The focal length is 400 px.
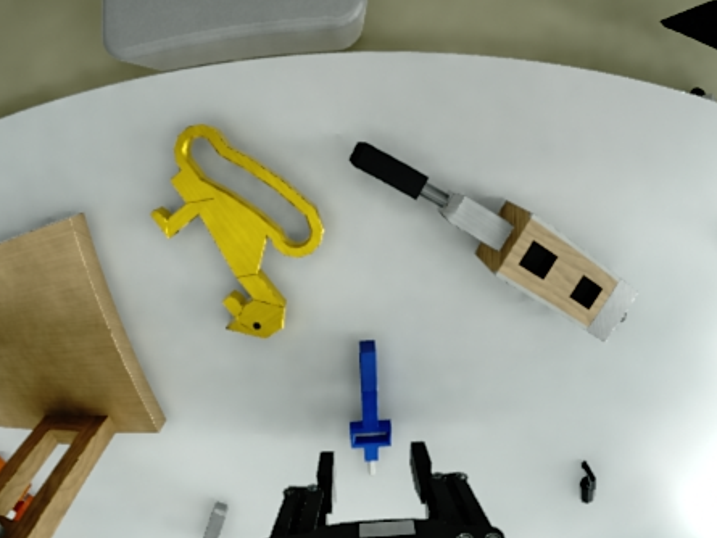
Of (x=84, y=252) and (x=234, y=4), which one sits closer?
(x=84, y=252)

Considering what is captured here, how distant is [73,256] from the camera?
15.4 cm

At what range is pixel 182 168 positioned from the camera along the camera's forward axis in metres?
0.15

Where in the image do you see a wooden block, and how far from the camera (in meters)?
(585,297), 0.158 meters

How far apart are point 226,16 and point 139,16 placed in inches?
6.47

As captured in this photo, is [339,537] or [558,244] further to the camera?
[558,244]

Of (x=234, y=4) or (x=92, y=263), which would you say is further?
(x=234, y=4)

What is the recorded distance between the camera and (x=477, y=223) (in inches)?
5.79

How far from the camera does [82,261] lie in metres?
0.15

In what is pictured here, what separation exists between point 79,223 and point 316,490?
0.536 feet

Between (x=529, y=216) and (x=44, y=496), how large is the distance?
245mm

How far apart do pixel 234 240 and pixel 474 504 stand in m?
0.15

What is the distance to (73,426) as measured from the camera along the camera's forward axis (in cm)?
17.7

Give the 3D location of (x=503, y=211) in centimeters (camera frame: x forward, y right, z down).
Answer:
(16.2, 6.2, -2.4)

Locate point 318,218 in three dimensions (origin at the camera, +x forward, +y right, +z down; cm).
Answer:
(15.7, -1.6, -2.0)

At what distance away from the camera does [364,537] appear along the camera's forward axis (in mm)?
122

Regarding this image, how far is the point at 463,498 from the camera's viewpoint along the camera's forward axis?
0.466ft

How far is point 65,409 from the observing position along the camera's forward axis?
185 mm
